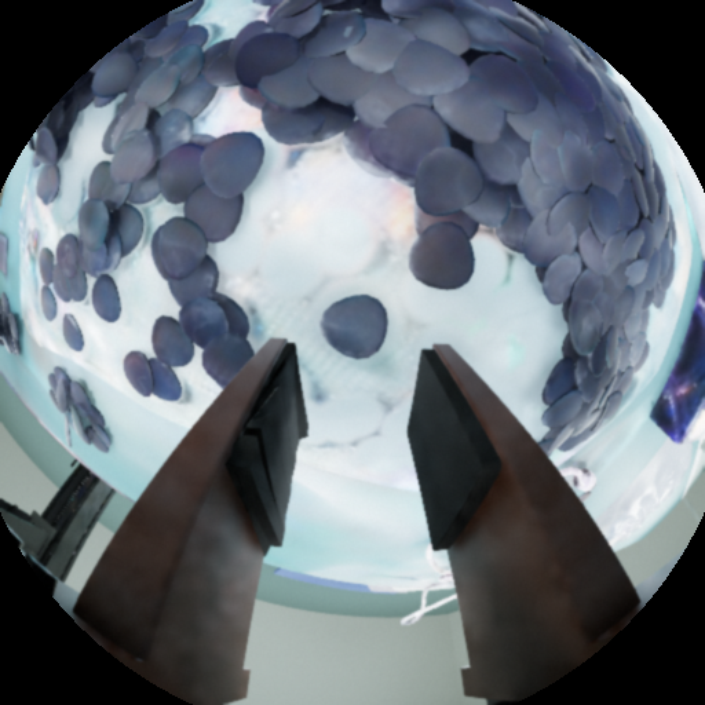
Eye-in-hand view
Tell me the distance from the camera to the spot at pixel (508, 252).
69 mm
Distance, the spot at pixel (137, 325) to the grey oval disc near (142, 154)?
62 mm
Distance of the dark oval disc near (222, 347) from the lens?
76 mm
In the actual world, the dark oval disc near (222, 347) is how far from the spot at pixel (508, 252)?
94 mm
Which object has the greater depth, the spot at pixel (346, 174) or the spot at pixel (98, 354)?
the spot at pixel (98, 354)
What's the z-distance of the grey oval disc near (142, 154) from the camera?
47 mm
